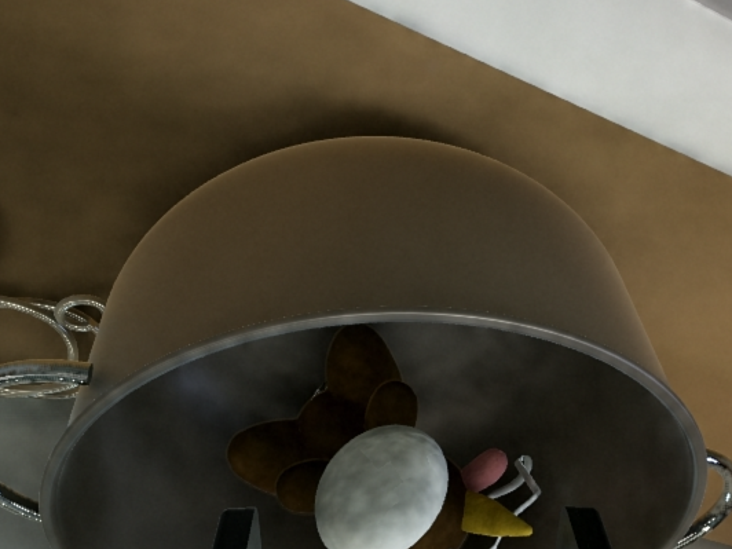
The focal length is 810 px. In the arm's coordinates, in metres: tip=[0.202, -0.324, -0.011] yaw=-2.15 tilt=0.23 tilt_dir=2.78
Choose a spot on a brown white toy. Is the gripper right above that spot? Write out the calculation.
Brown white toy: at (383, 457)
Going straight down, the gripper lands at: (404, 498)
Gap right in the picture ≈ -0.004 m
Gap up in the picture ≈ 0.004 m
Picture right, in the arm's axes = (cos(yaw), sin(yaw)) = (cos(-2.15), sin(-2.15)) = (-0.547, -0.837)
Picture up, in the arm's axes = (-sin(yaw), cos(yaw)) = (0.837, -0.547)
Move = gap right × picture right + gap up × picture up = -0.004 × (-0.547, -0.837) + 0.004 × (0.837, -0.547) = (0.006, 0.001) m
Goal = tip + move = (0.202, -0.324) + (0.006, 0.001) = (0.208, -0.323) m
Length of the move = √(0.006² + 0.001²) = 0.006 m
Lined up (within 0.02 m)? 0.006 < 0.02, so yes
